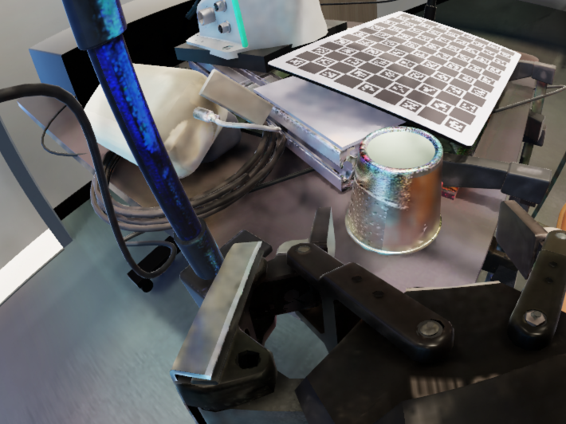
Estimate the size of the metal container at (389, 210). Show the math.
True size ≈ 9.0 cm
Opposite edges: (392, 255), (395, 126)
Apparent size = √((395 - 392)² + (255 - 126)²) = 129 px
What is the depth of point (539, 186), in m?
0.227
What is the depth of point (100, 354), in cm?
88.2
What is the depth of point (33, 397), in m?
0.722
